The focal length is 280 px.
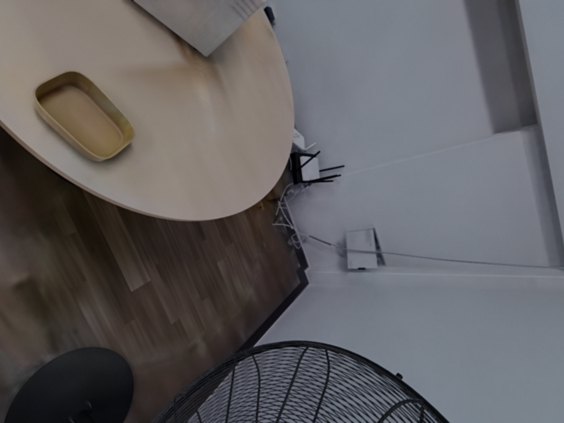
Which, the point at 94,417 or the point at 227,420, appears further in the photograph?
the point at 94,417

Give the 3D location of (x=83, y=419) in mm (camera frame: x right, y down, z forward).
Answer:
(-698, 728, 930)

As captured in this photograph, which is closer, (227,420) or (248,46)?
(227,420)

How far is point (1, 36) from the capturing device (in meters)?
0.474

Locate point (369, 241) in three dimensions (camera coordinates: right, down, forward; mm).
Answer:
(544, 187, 1781)

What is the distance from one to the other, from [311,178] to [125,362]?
4.543ft

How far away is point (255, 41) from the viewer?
1.039 metres

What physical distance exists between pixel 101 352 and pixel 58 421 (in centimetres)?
23.7

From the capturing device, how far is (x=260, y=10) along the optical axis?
1.093 m

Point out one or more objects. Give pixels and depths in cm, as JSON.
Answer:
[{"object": "router", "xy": [295, 168], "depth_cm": 172.5}, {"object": "yellow shallow dish", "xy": [83, 110], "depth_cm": 55.9}]

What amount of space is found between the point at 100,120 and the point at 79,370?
3.313 ft

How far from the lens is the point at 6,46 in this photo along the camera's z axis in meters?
0.478

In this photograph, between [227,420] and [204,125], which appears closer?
[227,420]

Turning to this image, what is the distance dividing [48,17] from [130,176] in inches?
13.83

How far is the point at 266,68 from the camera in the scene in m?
1.067

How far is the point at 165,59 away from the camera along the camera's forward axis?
0.731m

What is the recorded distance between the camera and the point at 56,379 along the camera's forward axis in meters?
0.976

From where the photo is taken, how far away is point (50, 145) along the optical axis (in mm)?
509
